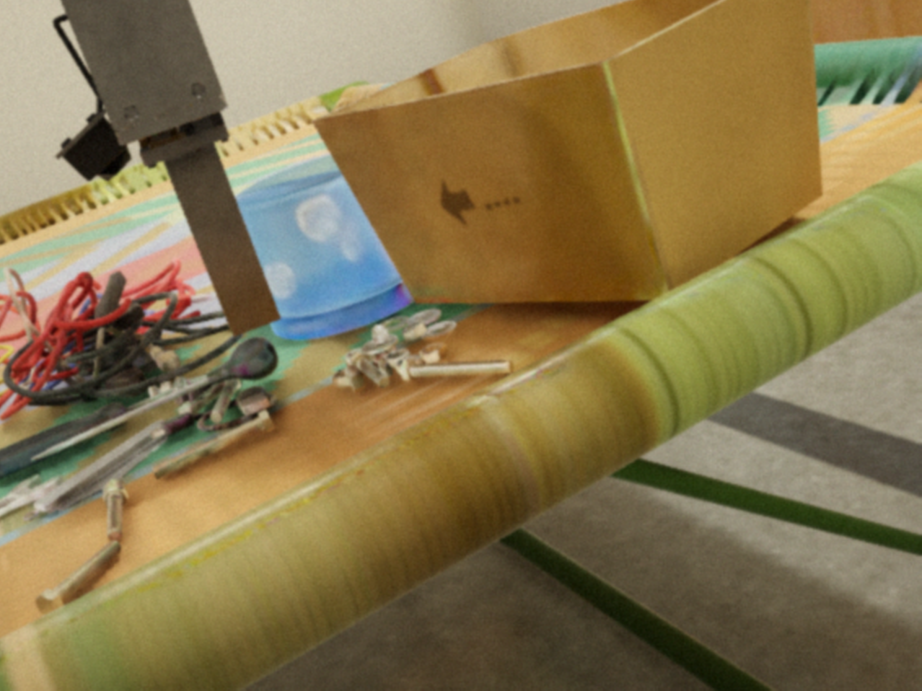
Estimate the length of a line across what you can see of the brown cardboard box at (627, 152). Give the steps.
Real size ≈ 21.8 cm
Endpoints: (370, 224), (817, 100)
Size in pixels = √((817 − 370)² + (224 − 100)²) = 464 px
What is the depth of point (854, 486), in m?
1.04
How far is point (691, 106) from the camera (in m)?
0.41
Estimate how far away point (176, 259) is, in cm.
68.4
